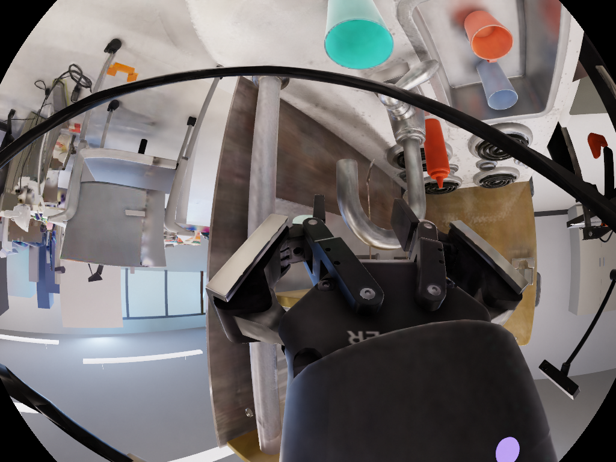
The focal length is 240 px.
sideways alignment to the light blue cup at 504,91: 23.9 cm to the right.
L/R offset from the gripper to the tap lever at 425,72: 7.1 cm to the right.
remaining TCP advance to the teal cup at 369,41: 4.7 cm.
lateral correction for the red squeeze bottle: 13.0 cm to the right.
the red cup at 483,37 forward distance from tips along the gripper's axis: 12.8 cm.
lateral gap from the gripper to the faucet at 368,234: 1.3 cm to the right.
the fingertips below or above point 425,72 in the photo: Below.
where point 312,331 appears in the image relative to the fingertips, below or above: Below.
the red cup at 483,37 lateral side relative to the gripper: Right.
